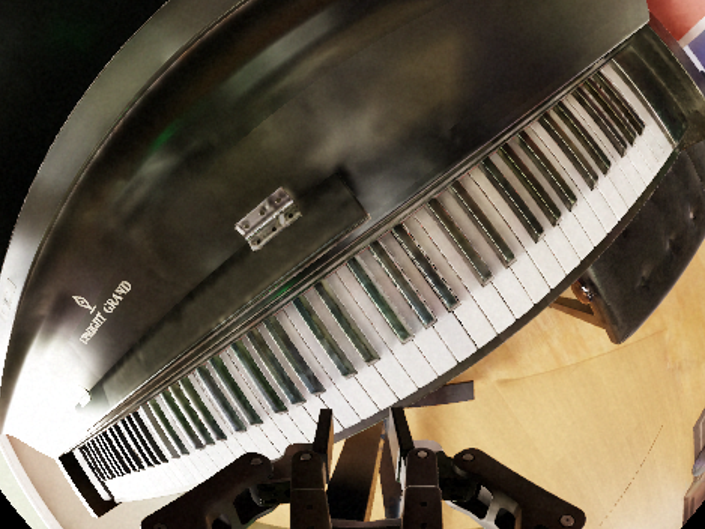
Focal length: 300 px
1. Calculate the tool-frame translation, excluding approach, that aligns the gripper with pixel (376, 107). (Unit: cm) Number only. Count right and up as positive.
[1.0, 17.7]
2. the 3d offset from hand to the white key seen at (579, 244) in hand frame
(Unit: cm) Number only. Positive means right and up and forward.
[22.8, 8.9, 11.5]
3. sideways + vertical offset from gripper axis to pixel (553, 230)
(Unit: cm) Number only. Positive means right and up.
[19.7, 10.2]
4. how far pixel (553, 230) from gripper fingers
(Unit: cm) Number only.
25.4
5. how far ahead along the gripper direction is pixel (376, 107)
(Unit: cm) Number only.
3.8
